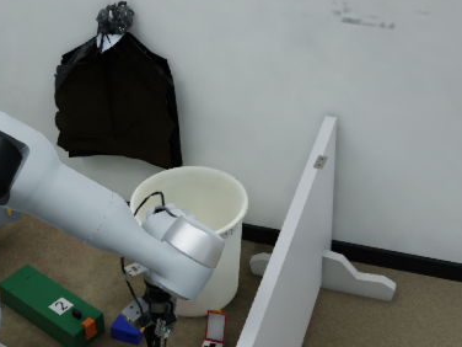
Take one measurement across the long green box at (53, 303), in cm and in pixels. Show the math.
Real size ≈ 10.4 cm
Edge pixels: (38, 327), (64, 288)
Size in pixels = √((64 - 38)² + (327 - 288)²) = 47 px
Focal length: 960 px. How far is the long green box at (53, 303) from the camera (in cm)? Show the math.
Distance = focal length · real size / size in pixels = 960 · 10.4 / 47 = 212.4 cm
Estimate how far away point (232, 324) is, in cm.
215.7
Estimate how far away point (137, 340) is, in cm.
209.9
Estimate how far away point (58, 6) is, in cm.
223.5
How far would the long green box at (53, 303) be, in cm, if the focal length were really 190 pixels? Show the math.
Distance = focal length · real size / size in pixels = 190 · 10.4 / 47 = 42.0 cm
